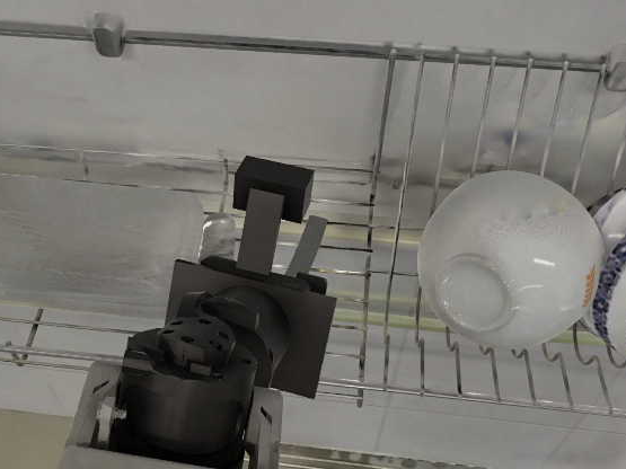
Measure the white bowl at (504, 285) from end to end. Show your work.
Actual size ≈ 13.1 cm
Endpoints: (446, 325), (574, 197)
Size in the image = √((574 − 446)² + (325 − 197)²) = 181 px
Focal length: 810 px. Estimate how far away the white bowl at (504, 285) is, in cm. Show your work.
Distance from the camera = focal length × actual size / size in the image = 810 × 13.1 / 181 = 58.6 cm
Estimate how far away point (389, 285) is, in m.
0.691
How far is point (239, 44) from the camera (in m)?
0.618
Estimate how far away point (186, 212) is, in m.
0.690
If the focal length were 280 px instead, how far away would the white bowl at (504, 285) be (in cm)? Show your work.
Distance from the camera = focal length × actual size / size in the image = 280 × 13.1 / 181 = 20.3 cm
